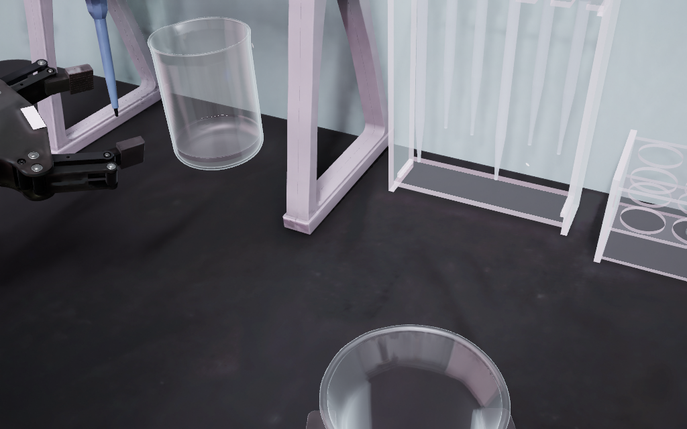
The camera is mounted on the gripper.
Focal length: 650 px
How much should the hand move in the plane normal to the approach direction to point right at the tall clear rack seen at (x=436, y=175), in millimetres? right 54 millimetres, then down 62 millimetres
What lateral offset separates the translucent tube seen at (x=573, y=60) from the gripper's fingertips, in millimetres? right 133 millimetres
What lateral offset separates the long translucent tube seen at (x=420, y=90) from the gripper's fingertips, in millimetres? right 34 millimetres
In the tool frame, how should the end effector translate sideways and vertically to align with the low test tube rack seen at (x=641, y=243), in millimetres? right 200 millimetres, then down 84 millimetres
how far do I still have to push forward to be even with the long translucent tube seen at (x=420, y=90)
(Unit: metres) 0.388 metres
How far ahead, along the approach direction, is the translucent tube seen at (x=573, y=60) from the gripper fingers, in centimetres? 32.2 centimetres
